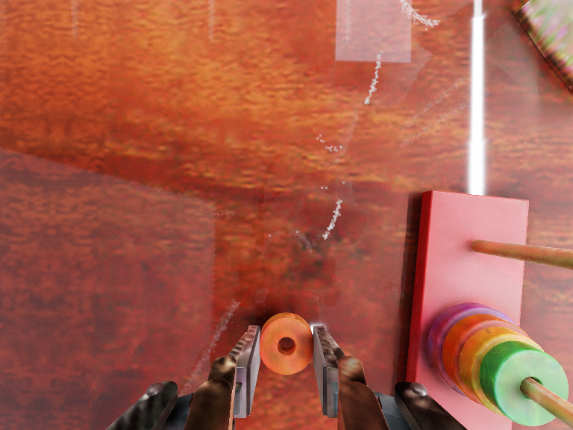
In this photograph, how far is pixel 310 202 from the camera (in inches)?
5.75

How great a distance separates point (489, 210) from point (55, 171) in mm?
278

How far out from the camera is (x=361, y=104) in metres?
0.15

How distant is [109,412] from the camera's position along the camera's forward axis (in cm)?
14.2

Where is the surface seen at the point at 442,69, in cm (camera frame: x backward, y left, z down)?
(-14.8, -10.4, -9.7)

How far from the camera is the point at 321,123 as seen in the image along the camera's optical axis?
14.7 centimetres

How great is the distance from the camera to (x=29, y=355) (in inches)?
5.65

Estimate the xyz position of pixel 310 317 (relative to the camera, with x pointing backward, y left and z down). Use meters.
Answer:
(-0.144, -0.015, 0.066)

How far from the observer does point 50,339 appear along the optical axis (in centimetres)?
14.4

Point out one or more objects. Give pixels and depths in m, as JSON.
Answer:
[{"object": "orange hanoi block", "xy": [301, 355], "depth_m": 0.119}, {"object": "purple large hanoi block", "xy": [441, 334], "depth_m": 0.125}, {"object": "green block", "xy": [508, 396], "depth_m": 0.100}, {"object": "yellow block", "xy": [477, 353], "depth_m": 0.108}]

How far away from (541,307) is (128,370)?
26.9 cm

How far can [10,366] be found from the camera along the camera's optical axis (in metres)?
0.14

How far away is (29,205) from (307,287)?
190mm

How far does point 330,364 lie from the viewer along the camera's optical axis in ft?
0.30

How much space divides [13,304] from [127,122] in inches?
5.50
